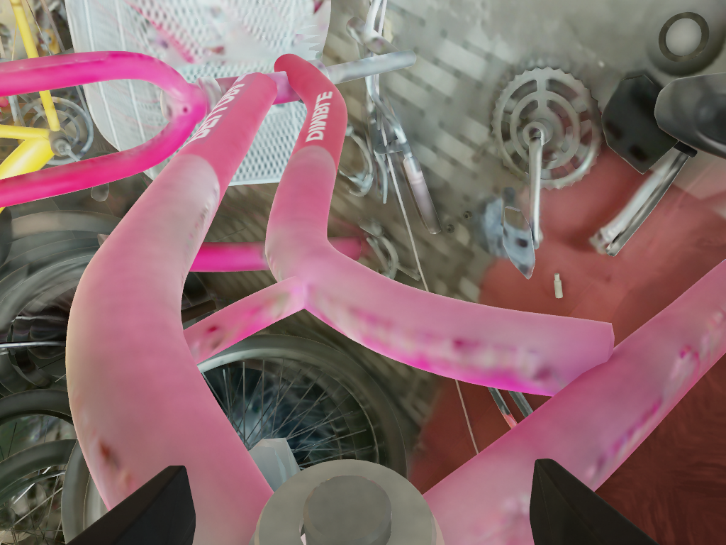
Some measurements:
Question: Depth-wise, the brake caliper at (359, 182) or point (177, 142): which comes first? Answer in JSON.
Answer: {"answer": "point (177, 142)"}

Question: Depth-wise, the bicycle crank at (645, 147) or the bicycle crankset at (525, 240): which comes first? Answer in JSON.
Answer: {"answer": "bicycle crank"}

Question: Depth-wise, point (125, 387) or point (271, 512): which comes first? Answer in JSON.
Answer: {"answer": "point (271, 512)"}

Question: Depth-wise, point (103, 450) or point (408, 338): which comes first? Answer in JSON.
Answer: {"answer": "point (103, 450)"}

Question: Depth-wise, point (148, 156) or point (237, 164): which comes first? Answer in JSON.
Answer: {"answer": "point (237, 164)"}

